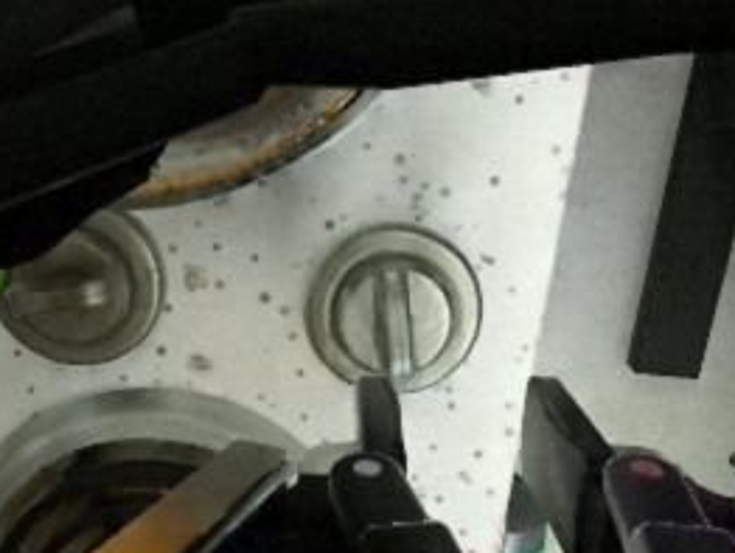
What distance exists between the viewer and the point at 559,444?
0.476 feet

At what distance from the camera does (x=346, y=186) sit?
0.733 feet

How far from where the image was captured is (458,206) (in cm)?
22.7

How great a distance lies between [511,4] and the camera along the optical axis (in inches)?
1.18

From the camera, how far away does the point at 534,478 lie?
0.161 metres

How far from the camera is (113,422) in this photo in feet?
0.754

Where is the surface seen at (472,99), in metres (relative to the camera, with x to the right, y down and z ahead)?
(0.029, -0.050, 0.218)

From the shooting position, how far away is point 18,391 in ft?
0.780

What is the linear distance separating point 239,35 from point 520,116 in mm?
196

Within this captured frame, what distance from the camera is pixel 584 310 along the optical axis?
0.847 meters

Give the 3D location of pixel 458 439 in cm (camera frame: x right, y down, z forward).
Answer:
(2.8, 5.2, 24.9)

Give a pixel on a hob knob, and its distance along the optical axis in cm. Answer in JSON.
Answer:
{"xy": [385, 310], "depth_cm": 21.4}

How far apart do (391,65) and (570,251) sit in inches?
32.42
